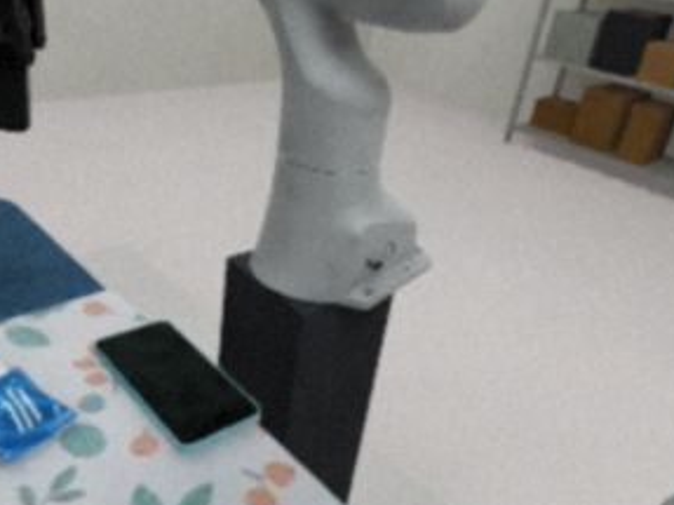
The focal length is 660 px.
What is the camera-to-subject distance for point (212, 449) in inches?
19.43

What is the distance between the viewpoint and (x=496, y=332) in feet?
6.974

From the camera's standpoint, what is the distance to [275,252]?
69.9 centimetres

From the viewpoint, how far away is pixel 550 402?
185.0 centimetres

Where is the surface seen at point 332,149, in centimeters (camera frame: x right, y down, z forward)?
(-0.6, -10.0, 63.7)

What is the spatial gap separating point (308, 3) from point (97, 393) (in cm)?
38.8

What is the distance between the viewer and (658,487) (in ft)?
5.341

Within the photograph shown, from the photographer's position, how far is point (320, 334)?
709 mm

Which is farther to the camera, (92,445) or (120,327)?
(120,327)

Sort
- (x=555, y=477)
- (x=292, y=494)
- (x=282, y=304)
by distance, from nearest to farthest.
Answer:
(x=292, y=494) < (x=282, y=304) < (x=555, y=477)

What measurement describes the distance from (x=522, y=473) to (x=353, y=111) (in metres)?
1.242

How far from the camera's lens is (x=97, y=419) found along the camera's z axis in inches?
19.74

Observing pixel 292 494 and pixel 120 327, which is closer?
pixel 292 494

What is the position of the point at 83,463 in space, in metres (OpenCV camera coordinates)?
(-0.182, 0.151, 0.463)

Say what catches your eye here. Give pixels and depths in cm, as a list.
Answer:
- black smartphone (144, 369): 54.3 cm

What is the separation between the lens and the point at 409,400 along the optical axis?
1.761 m

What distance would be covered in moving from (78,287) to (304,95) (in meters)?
0.300

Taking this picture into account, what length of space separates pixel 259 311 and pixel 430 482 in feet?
3.129
